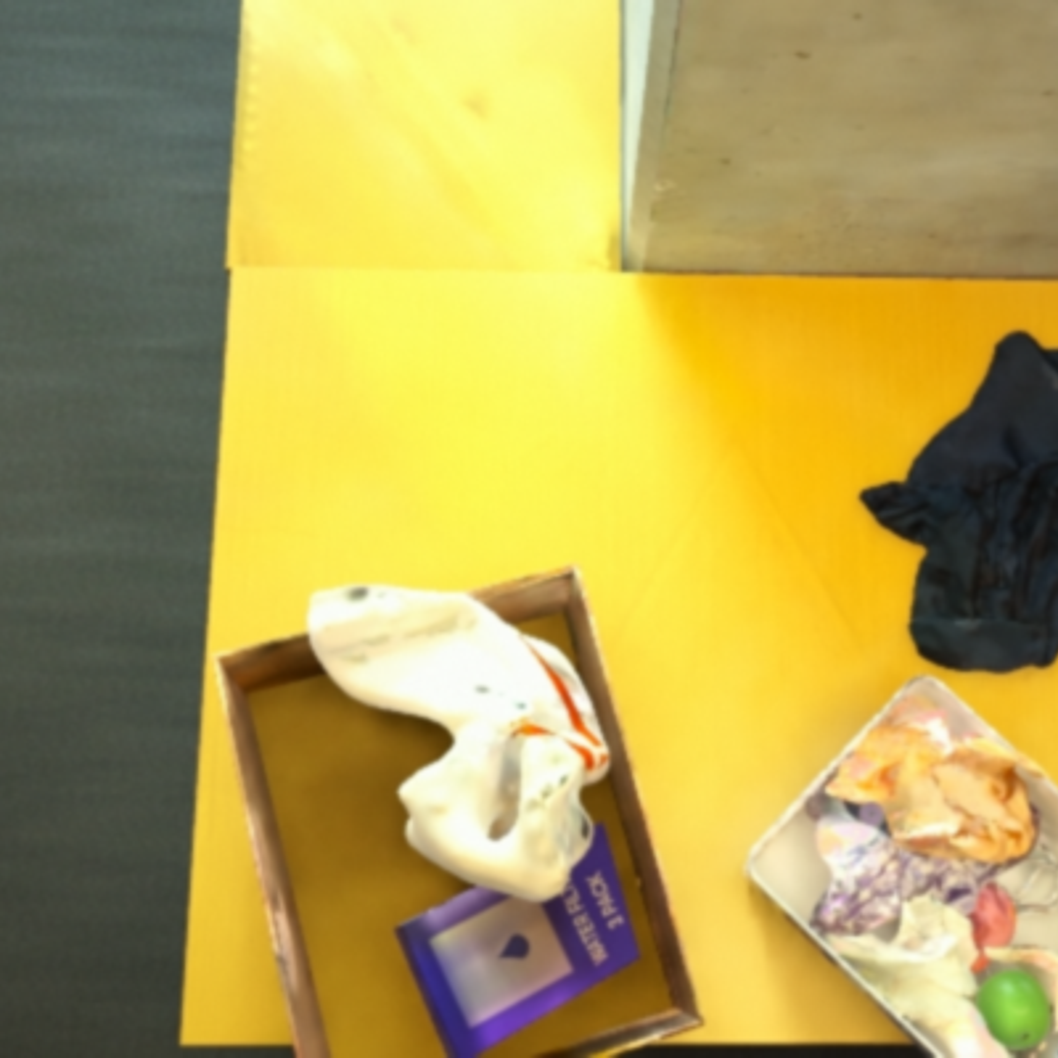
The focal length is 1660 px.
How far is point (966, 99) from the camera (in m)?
1.647
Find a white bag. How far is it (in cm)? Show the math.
Pixel: (525, 702)
Edge pixels: (408, 590), (560, 893)
Apparent span = sqrt((560 - 408)**2 + (893 - 590)**2) = 339 px
Physical span ~ 32.1 cm
Depth = focal length * physical span / apparent span = 1660 * 32.1 / 339 = 157.2 cm
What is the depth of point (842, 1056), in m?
2.528
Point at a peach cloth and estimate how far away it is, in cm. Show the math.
Pixel: (935, 805)
Edge pixels: (908, 851), (976, 733)
Apparent span = sqrt((976 - 908)**2 + (851 - 733)**2) = 136 px
Physical span ~ 14.8 cm
Depth = focal length * physical span / apparent span = 1660 * 14.8 / 136 = 180.6 cm
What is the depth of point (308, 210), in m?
2.049
